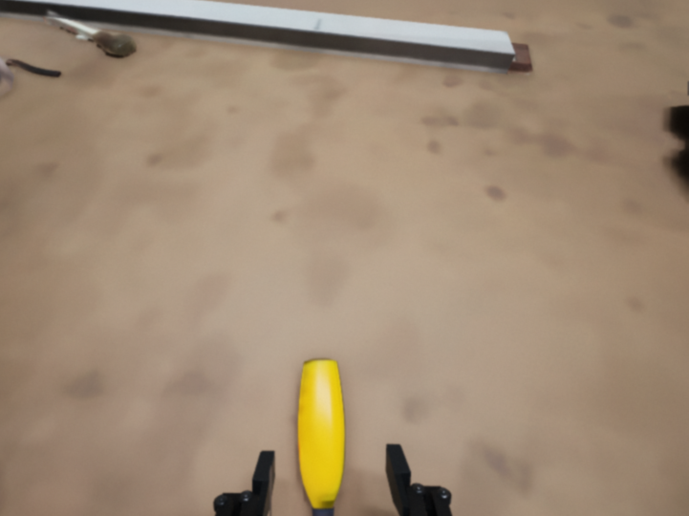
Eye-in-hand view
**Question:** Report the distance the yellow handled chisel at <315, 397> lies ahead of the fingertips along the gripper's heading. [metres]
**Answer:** 0.052

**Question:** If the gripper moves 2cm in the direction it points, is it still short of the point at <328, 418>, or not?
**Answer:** yes

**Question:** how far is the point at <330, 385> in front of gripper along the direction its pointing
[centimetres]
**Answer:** 5.7

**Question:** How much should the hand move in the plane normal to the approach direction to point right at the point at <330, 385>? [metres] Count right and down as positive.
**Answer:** (0.001, -0.010)

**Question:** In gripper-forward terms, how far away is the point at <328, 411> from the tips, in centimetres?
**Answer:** 4.7

